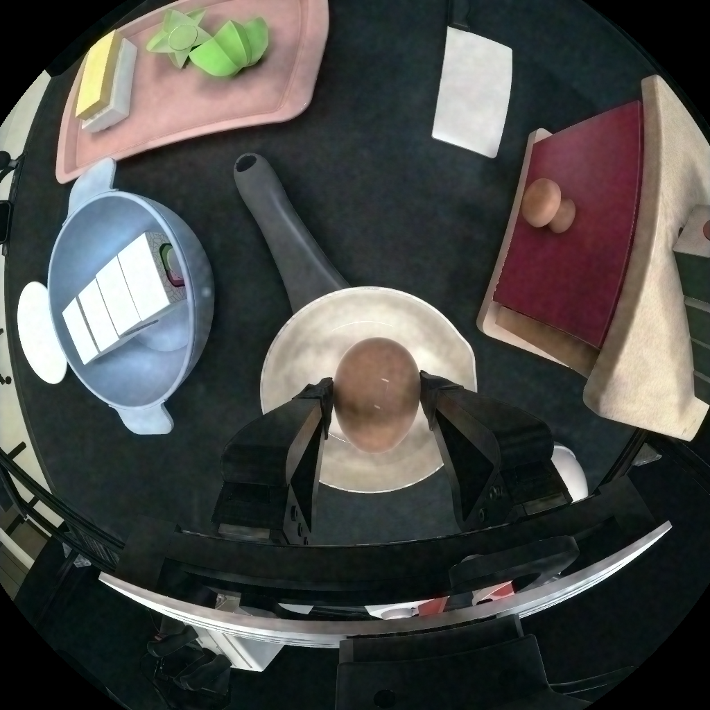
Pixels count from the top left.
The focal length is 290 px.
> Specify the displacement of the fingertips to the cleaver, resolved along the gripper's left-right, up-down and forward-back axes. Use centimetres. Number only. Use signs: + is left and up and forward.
-6, 18, 6
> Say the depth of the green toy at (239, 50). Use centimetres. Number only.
8
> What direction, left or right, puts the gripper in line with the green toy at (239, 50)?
left
